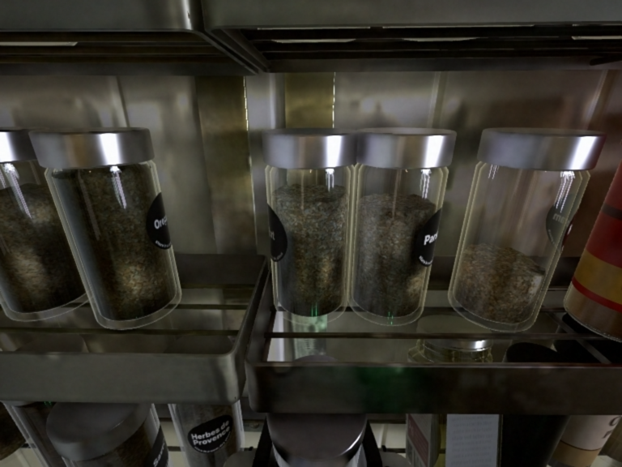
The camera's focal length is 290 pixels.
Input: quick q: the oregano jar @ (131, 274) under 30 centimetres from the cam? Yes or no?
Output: Yes.
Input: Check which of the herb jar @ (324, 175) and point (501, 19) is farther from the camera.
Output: herb jar @ (324, 175)
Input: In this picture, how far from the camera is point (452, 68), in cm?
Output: 14.0
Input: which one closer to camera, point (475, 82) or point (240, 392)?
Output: point (240, 392)
